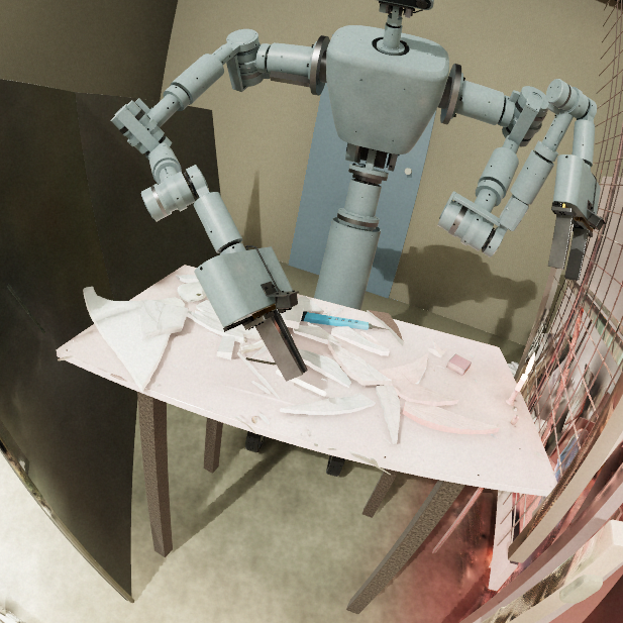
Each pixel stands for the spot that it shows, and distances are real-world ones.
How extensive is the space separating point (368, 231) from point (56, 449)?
1013mm

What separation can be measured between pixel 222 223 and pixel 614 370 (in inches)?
49.57

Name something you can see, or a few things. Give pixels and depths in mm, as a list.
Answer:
- large white sheet offcut (112,322): 627 mm
- creased white slab (173,319): 662 mm

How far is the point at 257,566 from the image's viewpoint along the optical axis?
96.0 centimetres

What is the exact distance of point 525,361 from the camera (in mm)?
1177

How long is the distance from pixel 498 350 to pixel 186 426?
114.0 cm

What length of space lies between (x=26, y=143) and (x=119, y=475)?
3.101 feet

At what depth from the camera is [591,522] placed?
0.41 m

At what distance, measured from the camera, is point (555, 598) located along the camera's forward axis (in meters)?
0.36

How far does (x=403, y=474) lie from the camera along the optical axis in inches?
56.03

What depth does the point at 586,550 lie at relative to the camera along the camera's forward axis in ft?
1.11

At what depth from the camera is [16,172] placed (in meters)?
0.60

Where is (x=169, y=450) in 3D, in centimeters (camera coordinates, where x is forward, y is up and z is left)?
(128.3, -50.9, 50.8)

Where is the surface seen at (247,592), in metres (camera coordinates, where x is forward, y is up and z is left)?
(0.878, -0.782, 0.163)

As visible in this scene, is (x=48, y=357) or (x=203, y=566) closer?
(x=48, y=357)

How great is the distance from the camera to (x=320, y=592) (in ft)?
3.02

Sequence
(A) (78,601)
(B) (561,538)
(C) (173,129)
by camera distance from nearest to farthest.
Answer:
(B) (561,538) < (A) (78,601) < (C) (173,129)

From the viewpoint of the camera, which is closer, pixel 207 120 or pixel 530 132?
pixel 530 132
